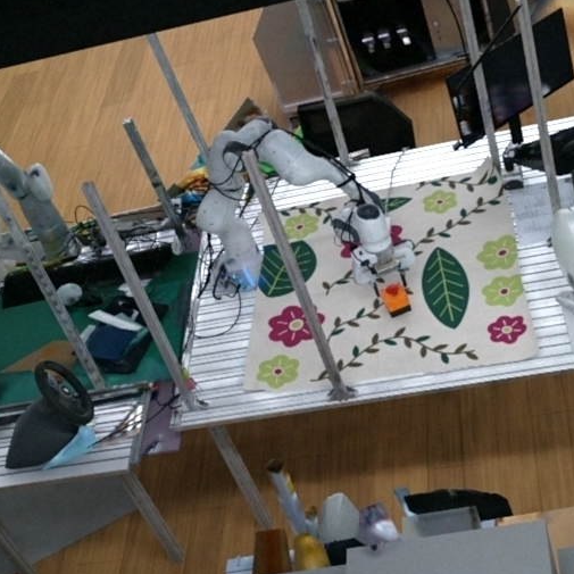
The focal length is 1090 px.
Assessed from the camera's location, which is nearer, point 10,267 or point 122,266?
point 122,266

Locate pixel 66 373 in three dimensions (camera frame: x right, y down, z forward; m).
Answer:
(-0.721, 0.282, 3.546)

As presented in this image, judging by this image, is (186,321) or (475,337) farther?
(186,321)

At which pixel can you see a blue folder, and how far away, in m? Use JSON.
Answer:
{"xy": [109, 343], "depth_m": 3.817}

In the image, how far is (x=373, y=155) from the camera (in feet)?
14.772

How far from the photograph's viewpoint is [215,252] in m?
3.999

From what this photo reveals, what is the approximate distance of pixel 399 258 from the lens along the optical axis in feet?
11.023

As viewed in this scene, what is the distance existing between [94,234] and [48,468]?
1.152 m

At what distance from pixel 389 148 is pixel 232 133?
123.0 centimetres

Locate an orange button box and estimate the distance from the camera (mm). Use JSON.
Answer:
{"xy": [392, 302], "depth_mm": 3432}

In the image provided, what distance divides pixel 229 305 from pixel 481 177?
3.278 feet

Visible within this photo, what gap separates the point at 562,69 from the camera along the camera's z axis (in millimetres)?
3797

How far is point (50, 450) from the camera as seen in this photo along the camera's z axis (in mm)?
3492

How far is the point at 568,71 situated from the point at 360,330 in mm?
1220

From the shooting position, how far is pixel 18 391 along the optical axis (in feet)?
12.595

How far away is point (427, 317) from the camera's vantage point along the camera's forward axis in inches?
135.02

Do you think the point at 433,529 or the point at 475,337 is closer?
the point at 433,529

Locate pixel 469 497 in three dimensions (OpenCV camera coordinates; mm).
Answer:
(478, 550, 2836)

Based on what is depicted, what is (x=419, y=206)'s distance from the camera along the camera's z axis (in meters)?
3.836
